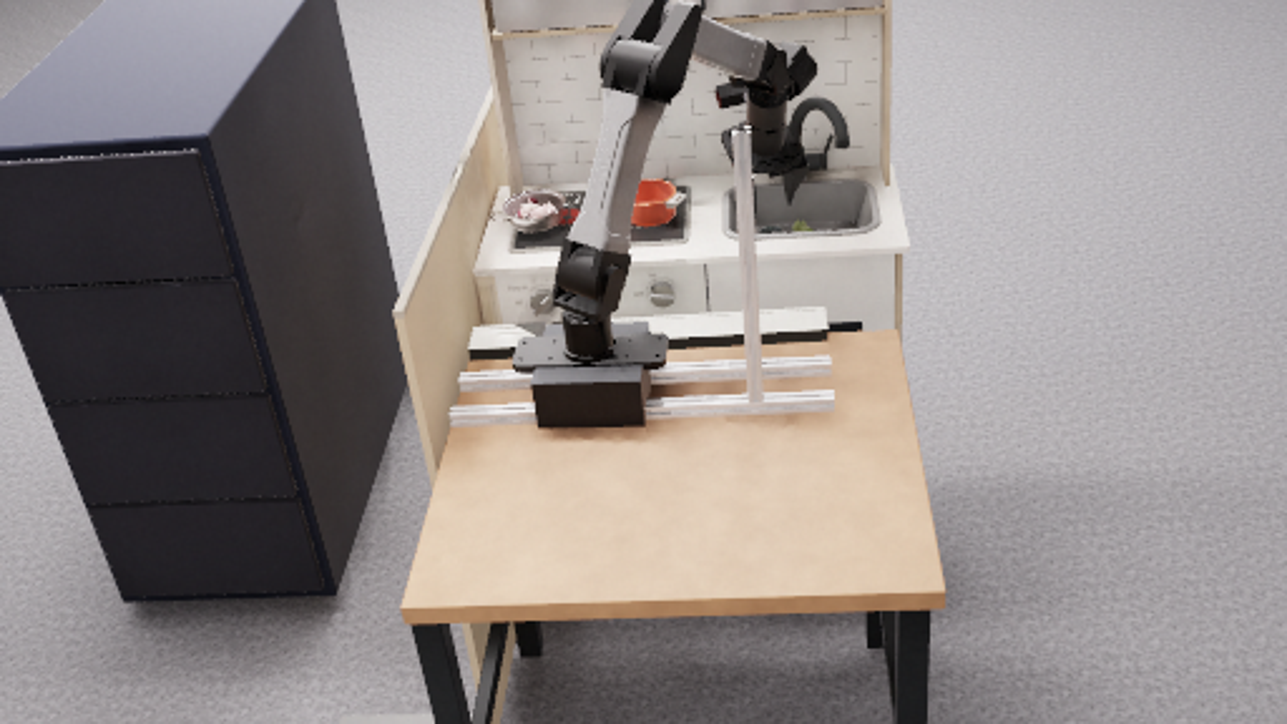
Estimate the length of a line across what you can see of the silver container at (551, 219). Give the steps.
Physical span ≈ 9.7 cm
Edge pixels: (502, 209), (565, 209)
Span in the image = 565 - 502 = 63 px
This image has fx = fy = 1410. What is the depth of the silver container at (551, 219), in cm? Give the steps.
Distance = focal length * physical span / span in the image = 1410 * 9.7 / 63 = 217.1 cm
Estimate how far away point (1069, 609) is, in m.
2.28
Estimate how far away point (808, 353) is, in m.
1.93
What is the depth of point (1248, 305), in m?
2.96
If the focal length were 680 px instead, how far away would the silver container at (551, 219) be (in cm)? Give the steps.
Distance = focal length * physical span / span in the image = 680 * 9.7 / 63 = 104.7 cm
